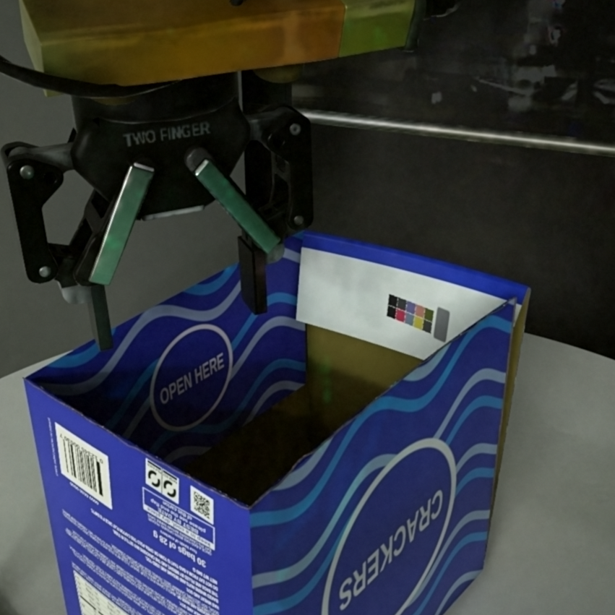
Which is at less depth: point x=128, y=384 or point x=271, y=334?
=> point x=128, y=384
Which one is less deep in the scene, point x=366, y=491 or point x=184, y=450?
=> point x=366, y=491
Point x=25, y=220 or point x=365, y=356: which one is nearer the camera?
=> point x=25, y=220
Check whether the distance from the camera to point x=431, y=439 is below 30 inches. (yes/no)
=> yes
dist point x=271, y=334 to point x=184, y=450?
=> 4.0 inches
